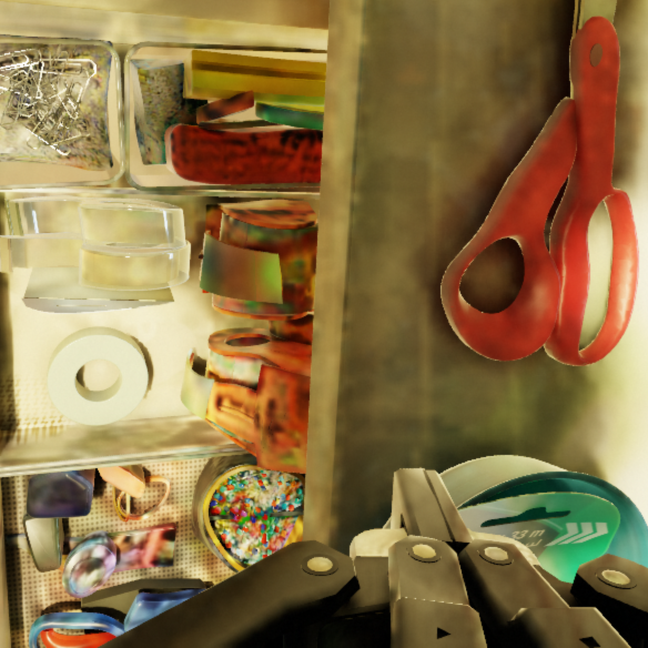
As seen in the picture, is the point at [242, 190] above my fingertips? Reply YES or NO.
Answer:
YES
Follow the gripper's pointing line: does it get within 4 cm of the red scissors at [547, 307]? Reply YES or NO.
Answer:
NO
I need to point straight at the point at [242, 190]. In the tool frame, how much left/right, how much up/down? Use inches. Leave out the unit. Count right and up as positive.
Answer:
[-2.4, 3.0]
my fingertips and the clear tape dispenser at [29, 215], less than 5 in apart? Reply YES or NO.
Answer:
NO
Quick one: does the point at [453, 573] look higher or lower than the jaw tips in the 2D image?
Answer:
lower
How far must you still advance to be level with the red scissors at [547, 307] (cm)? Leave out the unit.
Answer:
9.3
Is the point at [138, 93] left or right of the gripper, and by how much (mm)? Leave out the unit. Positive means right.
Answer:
-114
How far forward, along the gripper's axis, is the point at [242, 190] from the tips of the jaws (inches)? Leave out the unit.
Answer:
10.8
